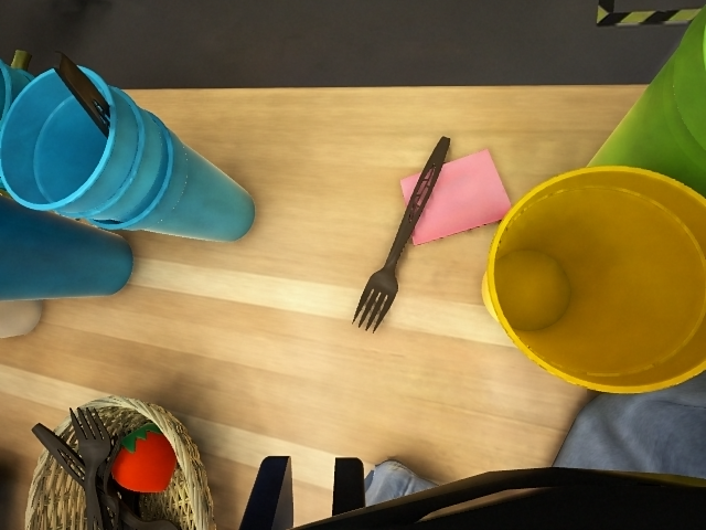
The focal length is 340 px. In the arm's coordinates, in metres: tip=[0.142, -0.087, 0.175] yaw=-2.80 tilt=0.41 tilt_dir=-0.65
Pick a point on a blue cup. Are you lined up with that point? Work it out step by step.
Blue cup: at (136, 194)
Spot straight below the gripper: (399, 364)
Offset right in the picture: about -0.128 m
Offset up in the picture: about 0.105 m
Picture right, in the arm's axes = (cos(yaw), sin(yaw)) = (cos(-2.80), sin(-2.80)) = (-0.942, -0.335)
Picture up, in the arm's axes = (-sin(yaw), cos(yaw)) = (0.335, -0.942)
Move = offset right * picture right + offset up * picture up = -0.128 * (-0.942, -0.335) + 0.105 * (0.335, -0.942) = (0.156, -0.056) m
Goal = tip + move = (0.142, -0.087) + (0.156, -0.056) = (0.298, -0.143) m
Distance to move = sqrt(0.156^2 + (-0.056)^2) = 0.166 m
Lined up (within 0.02 m)? 0.166 >= 0.02, so no
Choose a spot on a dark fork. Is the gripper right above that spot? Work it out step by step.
Dark fork: at (52, 447)
Spot straight below the gripper: (399, 364)
Offset right in the picture: about -0.262 m
Offset up in the picture: about -0.064 m
Picture right, in the arm's axes = (cos(yaw), sin(yaw)) = (cos(-2.80), sin(-2.80)) = (-0.942, -0.335)
Picture up, in the arm's axes = (-sin(yaw), cos(yaw)) = (0.335, -0.942)
Move = offset right * picture right + offset up * picture up = -0.262 * (-0.942, -0.335) + (-0.064) * (0.335, -0.942) = (0.225, 0.148) m
Goal = tip + move = (0.142, -0.087) + (0.225, 0.148) = (0.367, 0.061) m
Distance to move = sqrt(0.225^2 + 0.148^2) = 0.269 m
Lined up (within 0.02 m)? 0.269 >= 0.02, so no
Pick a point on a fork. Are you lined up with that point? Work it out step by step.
Fork: at (63, 64)
Spot straight below the gripper: (399, 364)
Offset right in the picture: about -0.102 m
Offset up in the picture: about 0.133 m
Picture right, in the arm's axes = (cos(yaw), sin(yaw)) = (cos(-2.80), sin(-2.80)) = (-0.942, -0.335)
Picture up, in the arm's axes = (-sin(yaw), cos(yaw)) = (0.335, -0.942)
Move = offset right * picture right + offset up * picture up = -0.102 * (-0.942, -0.335) + 0.133 * (0.335, -0.942) = (0.141, -0.091) m
Goal = tip + move = (0.142, -0.087) + (0.141, -0.091) = (0.283, -0.178) m
Distance to move = sqrt(0.141^2 + (-0.091)^2) = 0.168 m
Lined up (within 0.02 m)? 0.168 >= 0.02, so no
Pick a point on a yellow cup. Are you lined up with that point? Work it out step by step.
Yellow cup: at (602, 257)
Spot straight below the gripper: (399, 364)
Offset right in the picture: about 0.122 m
Offset up in the picture: about 0.072 m
Picture right, in the arm's axes = (cos(yaw), sin(yaw)) = (cos(-2.80), sin(-2.80)) = (-0.942, -0.335)
Picture up, in the arm's axes = (-sin(yaw), cos(yaw)) = (0.335, -0.942)
Move = offset right * picture right + offset up * picture up = 0.122 * (-0.942, -0.335) + 0.072 * (0.335, -0.942) = (-0.091, -0.109) m
Goal = tip + move = (0.142, -0.087) + (-0.091, -0.109) = (0.051, -0.196) m
Distance to move = sqrt((-0.091)^2 + (-0.109)^2) = 0.142 m
Lined up (within 0.02 m)? 0.142 >= 0.02, so no
